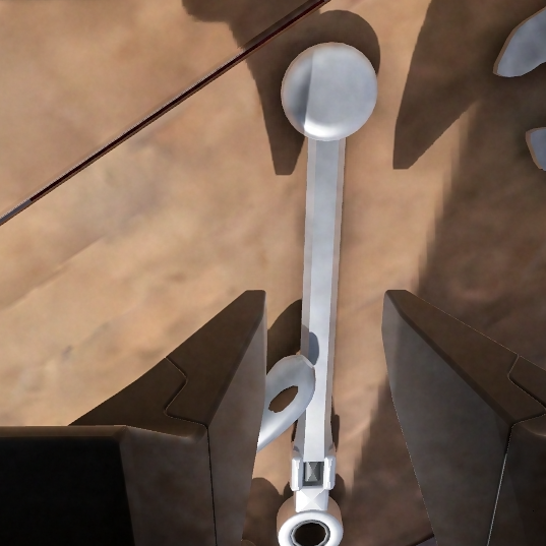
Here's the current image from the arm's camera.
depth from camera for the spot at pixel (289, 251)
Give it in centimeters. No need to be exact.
14 centimeters.
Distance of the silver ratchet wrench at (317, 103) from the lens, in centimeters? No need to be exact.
12 centimeters.
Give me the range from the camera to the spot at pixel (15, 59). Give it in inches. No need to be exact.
5 inches.
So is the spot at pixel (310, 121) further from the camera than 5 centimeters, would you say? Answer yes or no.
Yes.
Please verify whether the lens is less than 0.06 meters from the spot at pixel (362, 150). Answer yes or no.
No.
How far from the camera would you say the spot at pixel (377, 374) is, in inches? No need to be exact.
6 inches.
